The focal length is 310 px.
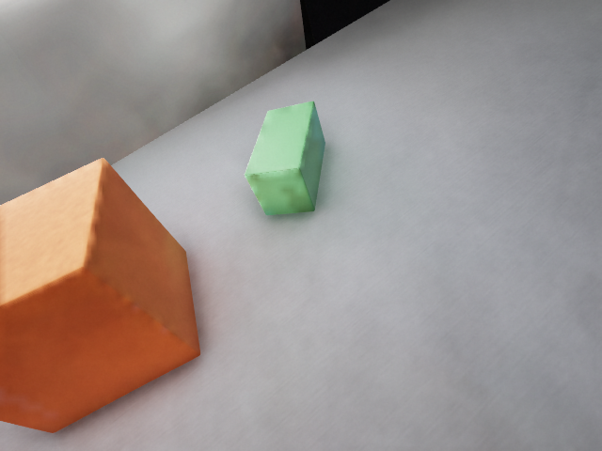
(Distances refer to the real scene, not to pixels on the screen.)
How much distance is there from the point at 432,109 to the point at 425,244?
99mm

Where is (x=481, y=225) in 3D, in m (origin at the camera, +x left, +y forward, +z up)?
(-0.069, 0.120, 0.000)

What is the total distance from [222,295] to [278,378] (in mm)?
45

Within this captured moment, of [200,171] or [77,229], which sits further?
[200,171]

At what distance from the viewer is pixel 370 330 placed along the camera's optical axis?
0.105 meters

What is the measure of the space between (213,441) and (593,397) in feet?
0.344

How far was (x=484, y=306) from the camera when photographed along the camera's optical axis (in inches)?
3.91

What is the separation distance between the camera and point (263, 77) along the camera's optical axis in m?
0.291

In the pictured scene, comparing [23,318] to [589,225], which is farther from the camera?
[589,225]

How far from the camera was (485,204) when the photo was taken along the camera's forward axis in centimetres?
12.5

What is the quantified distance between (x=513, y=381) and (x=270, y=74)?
0.290 metres

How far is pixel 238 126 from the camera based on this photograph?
0.781 ft

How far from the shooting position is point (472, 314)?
9.9 cm

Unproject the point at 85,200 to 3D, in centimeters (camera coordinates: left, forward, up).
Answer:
(6.8, 9.8, 0.8)

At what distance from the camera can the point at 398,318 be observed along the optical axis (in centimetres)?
10.5

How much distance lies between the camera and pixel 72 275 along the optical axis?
0.252 feet
